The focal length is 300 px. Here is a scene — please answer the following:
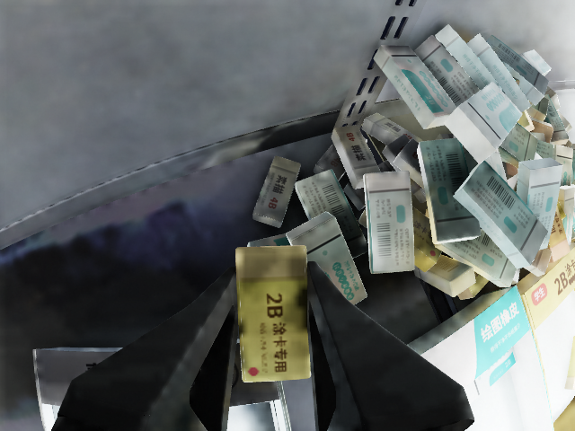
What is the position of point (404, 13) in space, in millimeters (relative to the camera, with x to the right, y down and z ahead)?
(62, -108, 124)

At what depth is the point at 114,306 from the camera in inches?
5.97

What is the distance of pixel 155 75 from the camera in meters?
0.109

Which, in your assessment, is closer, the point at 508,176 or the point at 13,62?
the point at 13,62

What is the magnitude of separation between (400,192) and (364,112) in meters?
0.091

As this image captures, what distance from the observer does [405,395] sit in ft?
0.124

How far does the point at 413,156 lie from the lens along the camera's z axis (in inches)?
6.35

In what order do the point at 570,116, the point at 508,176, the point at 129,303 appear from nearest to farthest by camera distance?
the point at 129,303 → the point at 508,176 → the point at 570,116

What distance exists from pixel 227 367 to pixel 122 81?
0.389 ft

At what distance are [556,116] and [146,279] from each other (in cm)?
37.6

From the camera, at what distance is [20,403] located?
113 mm

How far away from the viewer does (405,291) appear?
176 millimetres

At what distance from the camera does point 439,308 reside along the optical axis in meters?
0.188

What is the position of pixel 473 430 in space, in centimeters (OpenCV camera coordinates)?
(13.0, 15.0, 14.0)

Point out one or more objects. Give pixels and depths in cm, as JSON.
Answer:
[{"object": "loose yellow eraser", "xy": [279, 358], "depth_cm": 10.1}, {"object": "loose white teal eraser", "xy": [419, 98], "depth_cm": 13.5}]

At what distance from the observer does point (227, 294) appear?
0.090 metres

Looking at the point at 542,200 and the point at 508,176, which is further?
the point at 508,176

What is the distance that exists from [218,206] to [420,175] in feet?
0.404
